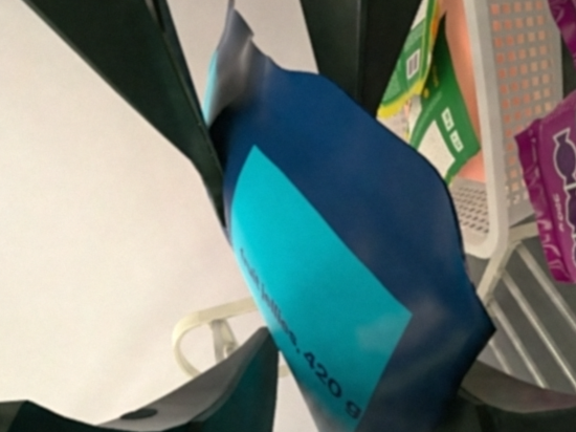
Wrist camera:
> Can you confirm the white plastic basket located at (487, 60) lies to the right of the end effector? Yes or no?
Yes.
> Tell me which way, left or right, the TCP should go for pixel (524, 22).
Right.
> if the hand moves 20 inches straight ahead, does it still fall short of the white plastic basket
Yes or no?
No.
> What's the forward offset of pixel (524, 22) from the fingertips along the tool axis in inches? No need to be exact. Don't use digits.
Eleven inches.
